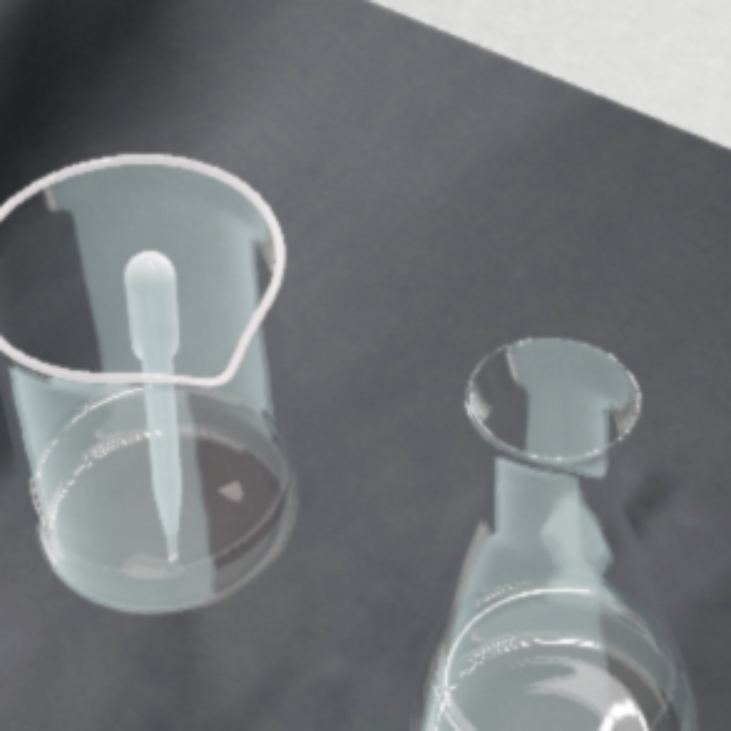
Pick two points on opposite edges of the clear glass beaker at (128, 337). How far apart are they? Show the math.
Physical size ≈ 14.3 cm
Edges: (119, 156), (143, 613)
Apparent size = √((143 - 119)² + (613 - 156)²) = 458 px
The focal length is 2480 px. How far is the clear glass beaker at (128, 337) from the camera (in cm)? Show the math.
Distance = focal length · physical size / apparent size = 2480 · 14.3 / 458 = 77.4 cm
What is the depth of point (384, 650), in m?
0.770
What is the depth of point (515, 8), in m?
2.167
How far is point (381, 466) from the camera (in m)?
0.823
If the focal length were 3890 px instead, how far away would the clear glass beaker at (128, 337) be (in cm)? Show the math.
Distance = focal length · physical size / apparent size = 3890 · 14.3 / 458 = 121.5 cm
